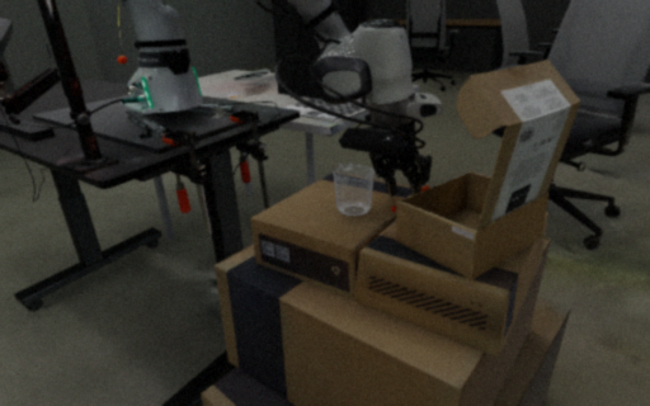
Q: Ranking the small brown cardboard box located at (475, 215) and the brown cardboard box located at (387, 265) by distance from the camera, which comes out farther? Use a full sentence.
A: Between the small brown cardboard box located at (475, 215) and the brown cardboard box located at (387, 265), the more distant from the lens is the small brown cardboard box.
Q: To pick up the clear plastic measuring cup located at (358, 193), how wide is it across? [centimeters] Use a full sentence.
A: The clear plastic measuring cup located at (358, 193) is approximately 7.1 centimetres in width.
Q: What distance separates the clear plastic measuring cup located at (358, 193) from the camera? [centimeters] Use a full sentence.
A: The photo places the clear plastic measuring cup located at (358, 193) at a depth of 81.8 centimetres.
